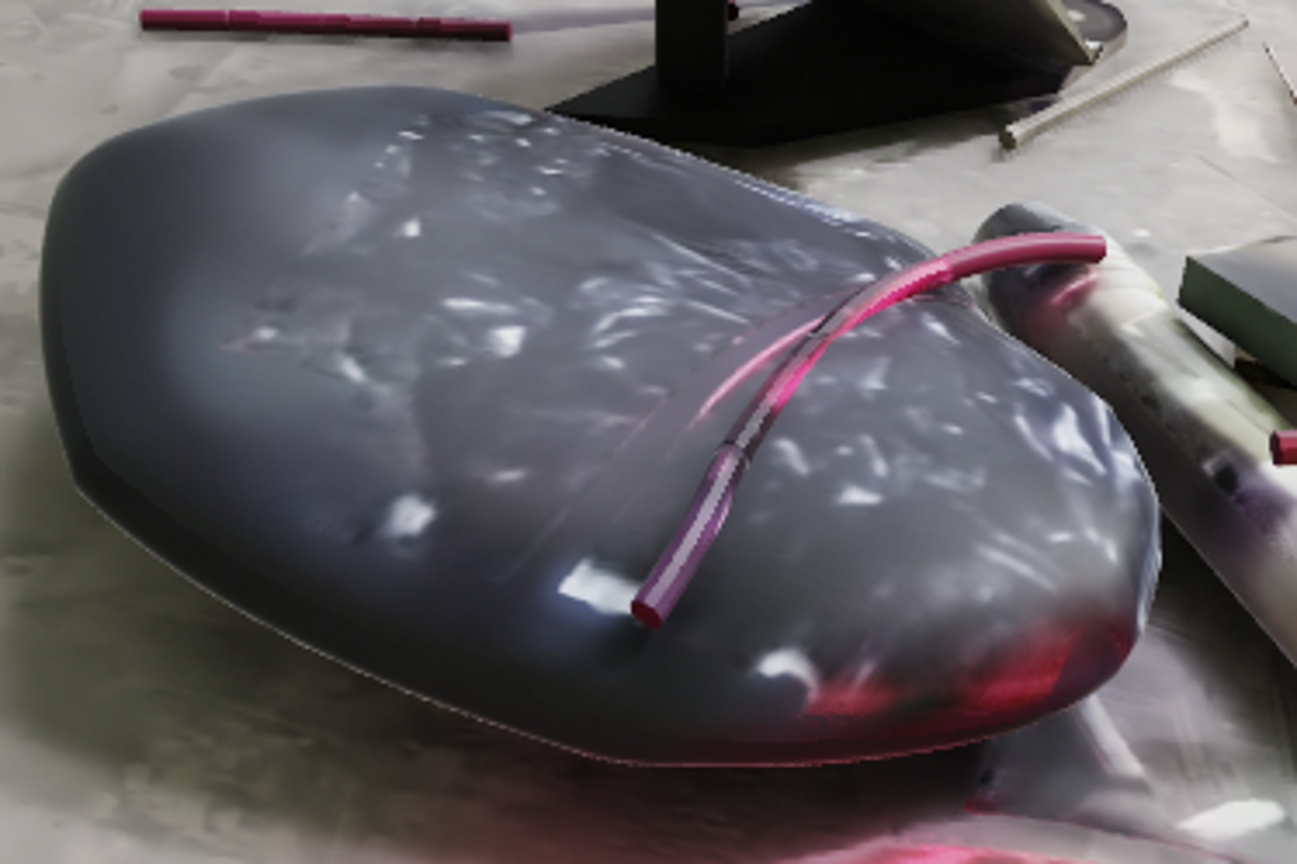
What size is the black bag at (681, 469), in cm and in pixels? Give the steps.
Physical span ≈ 21.0 cm
Endpoints: (41, 256), (1144, 623)
Apparent span = √((1144 − 41)² + (623 − 256)²) = 1162 px
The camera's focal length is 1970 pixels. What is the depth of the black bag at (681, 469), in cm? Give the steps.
Depth = focal length × physical span ÷ apparent span = 1970 × 21.0 ÷ 1162 = 35.6 cm
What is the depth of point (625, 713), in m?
0.305
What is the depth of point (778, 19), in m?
0.520
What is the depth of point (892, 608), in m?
0.313
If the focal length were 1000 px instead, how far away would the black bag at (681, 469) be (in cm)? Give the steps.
Depth = focal length × physical span ÷ apparent span = 1000 × 21.0 ÷ 1162 = 18.1 cm
